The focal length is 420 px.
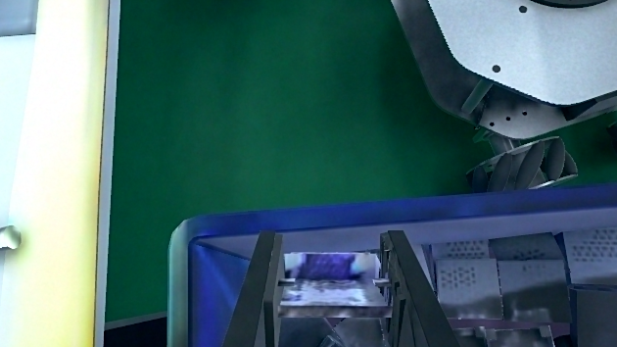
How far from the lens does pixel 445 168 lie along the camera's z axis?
0.923 metres

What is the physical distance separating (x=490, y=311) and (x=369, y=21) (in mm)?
862

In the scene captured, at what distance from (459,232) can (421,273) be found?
14.5cm

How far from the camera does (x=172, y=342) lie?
223 millimetres

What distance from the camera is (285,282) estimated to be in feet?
0.494

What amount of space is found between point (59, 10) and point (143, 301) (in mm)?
838

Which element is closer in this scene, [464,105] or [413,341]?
[413,341]

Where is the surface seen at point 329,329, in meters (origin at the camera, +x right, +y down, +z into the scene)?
(0.016, 0.120, 0.324)

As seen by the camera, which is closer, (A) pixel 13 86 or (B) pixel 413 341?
(B) pixel 413 341

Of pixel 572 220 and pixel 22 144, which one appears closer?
pixel 22 144

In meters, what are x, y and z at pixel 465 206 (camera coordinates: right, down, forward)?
(0.085, 0.018, 0.227)

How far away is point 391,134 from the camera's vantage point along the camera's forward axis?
951mm

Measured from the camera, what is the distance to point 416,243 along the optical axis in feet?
1.044

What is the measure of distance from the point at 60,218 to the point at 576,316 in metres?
0.312

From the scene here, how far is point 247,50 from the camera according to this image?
3.385 ft

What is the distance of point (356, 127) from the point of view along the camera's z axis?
962mm

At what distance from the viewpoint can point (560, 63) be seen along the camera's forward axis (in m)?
0.632
